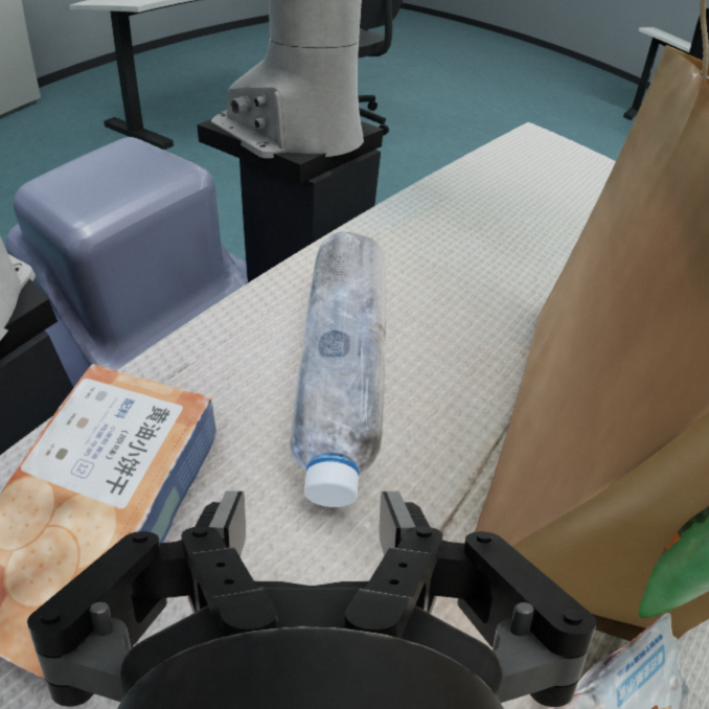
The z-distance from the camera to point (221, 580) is 11.5 centimetres.
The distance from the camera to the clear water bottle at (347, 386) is 32.1 centimetres.
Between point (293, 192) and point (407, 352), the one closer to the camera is point (407, 352).
